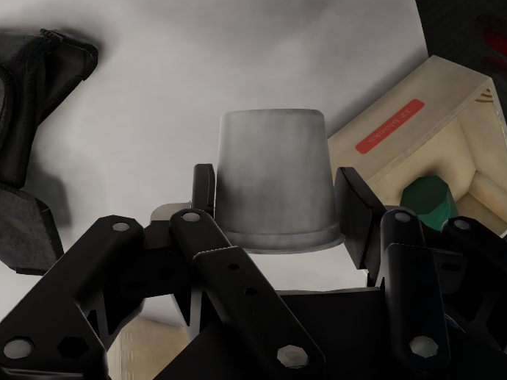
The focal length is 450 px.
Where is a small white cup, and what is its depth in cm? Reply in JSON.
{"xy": [296, 186], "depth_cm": 13.8}
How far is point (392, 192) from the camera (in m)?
0.312
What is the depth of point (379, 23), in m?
0.270
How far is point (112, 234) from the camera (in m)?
0.111
